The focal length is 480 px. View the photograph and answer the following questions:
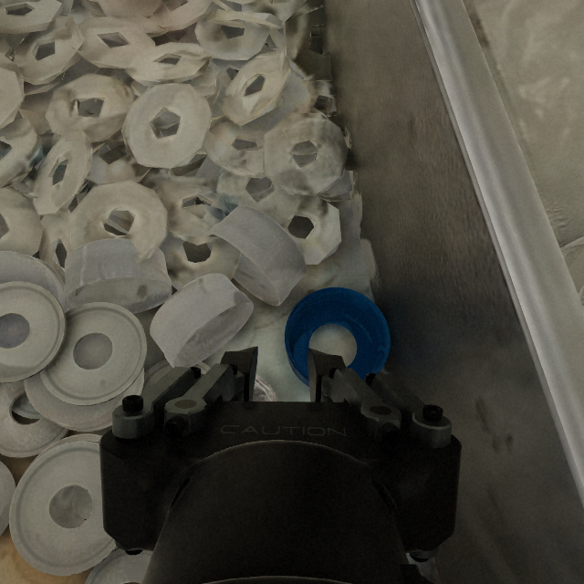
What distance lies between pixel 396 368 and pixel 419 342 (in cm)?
5.7

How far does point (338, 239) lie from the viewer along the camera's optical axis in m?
0.300

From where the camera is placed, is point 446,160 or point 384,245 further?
point 384,245

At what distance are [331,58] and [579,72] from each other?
158 millimetres

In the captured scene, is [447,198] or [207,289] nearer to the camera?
[447,198]

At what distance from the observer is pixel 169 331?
24.4 cm

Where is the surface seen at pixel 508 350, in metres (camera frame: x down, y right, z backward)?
(0.016, 0.061, -0.133)

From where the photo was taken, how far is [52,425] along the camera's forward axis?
26.6 cm

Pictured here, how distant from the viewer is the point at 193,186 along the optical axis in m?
0.298

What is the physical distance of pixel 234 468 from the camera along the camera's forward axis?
0.087 m

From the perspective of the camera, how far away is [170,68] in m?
0.294

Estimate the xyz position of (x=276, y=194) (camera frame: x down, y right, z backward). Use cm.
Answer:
(-6.0, -0.9, -29.5)

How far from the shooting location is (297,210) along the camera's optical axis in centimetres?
30.5

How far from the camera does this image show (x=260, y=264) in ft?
0.821

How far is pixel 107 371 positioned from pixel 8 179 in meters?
0.133

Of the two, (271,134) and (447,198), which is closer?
(447,198)

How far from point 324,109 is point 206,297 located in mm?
172
